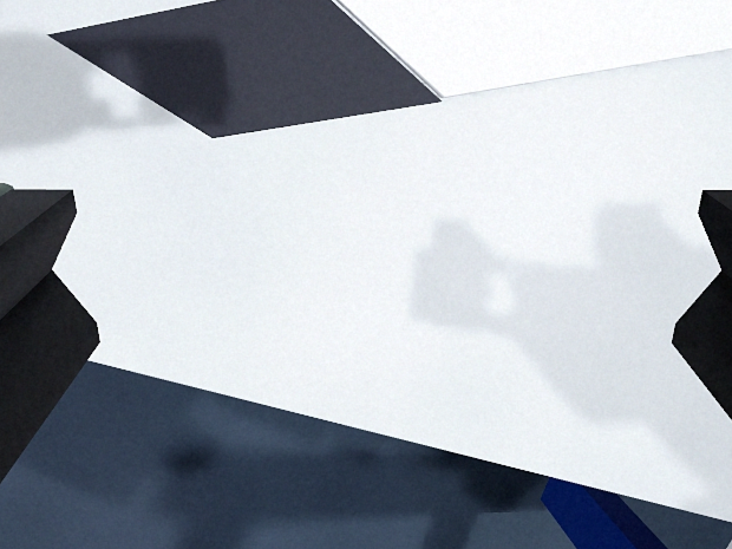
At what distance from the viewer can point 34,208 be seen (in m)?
0.079

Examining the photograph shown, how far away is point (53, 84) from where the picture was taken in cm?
28.2

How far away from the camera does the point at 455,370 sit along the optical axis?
0.340 m

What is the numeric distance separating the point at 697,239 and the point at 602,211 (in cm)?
5.3

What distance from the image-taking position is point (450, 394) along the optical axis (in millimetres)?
343

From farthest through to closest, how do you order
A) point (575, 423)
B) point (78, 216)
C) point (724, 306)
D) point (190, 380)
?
point (575, 423) > point (190, 380) > point (78, 216) > point (724, 306)

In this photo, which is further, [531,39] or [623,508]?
[623,508]

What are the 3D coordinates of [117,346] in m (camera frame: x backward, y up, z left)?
(-0.311, -0.032, 0.110)

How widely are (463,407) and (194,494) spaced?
93.7 cm

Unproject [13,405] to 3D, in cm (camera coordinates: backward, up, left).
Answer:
(-7.3, -1.4, 3.7)

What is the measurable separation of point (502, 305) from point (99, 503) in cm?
101.6

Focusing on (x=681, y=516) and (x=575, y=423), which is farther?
(x=681, y=516)

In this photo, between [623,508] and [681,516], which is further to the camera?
[681,516]

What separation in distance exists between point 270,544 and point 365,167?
41.47 inches

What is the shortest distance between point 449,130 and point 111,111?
0.143m

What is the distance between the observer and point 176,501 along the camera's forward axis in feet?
3.829

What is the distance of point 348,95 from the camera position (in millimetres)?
300

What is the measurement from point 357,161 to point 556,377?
14.8 cm

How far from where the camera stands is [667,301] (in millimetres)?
350

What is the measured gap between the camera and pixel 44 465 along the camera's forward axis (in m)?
1.116

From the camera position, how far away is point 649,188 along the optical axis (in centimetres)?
33.4

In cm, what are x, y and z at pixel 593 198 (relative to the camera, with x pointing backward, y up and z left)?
(-33.1, 3.6, -10.7)

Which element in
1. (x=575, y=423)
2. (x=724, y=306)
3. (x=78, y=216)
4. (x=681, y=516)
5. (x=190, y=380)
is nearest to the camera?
(x=724, y=306)
